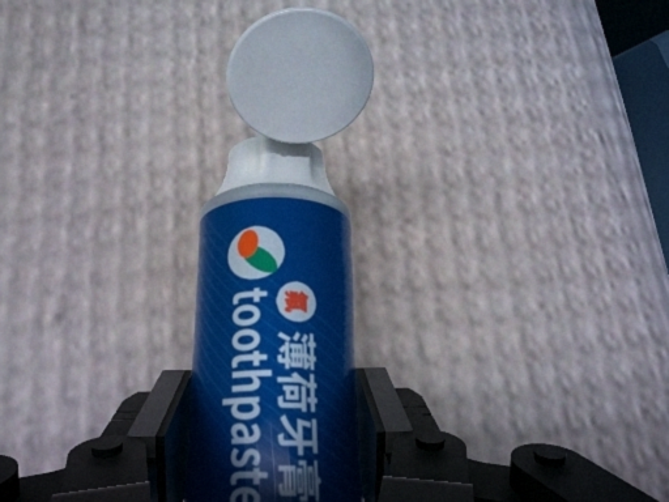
the toothpaste tube at (238, 441) z-depth = 13.0cm
the spot at (162, 39) z-depth = 23.0cm
the spot at (72, 306) z-depth = 19.7cm
the spot at (476, 381) z-depth = 19.5cm
the spot at (39, 371) z-depth = 19.0cm
the spot at (593, 388) z-depth = 19.6cm
closest between the spot at (229, 418) and the spot at (597, 75) = the spot at (229, 418)
